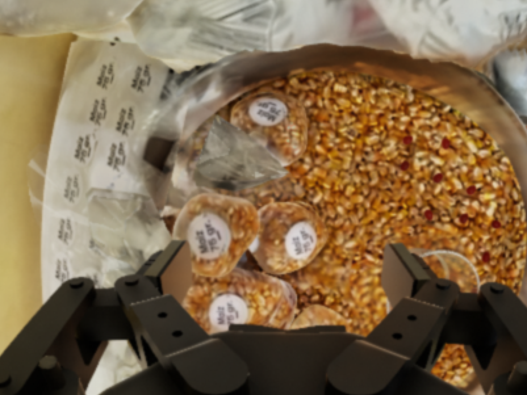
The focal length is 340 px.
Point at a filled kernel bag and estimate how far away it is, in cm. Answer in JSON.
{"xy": [195, 160], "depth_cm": 24.4}
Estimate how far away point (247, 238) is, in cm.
23.5
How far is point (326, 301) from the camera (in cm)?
30.2
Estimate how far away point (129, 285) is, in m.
0.097
